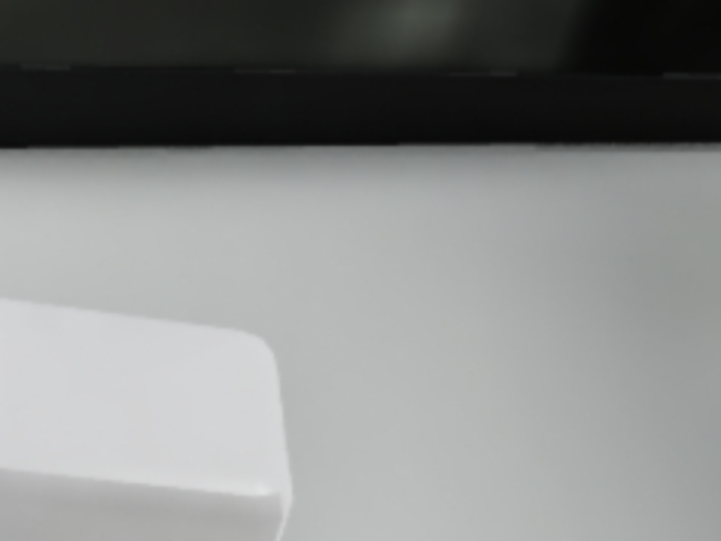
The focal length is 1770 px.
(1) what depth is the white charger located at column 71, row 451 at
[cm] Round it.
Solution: 18
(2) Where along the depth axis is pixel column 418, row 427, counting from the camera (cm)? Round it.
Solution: 24
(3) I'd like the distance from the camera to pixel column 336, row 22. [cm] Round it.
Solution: 28
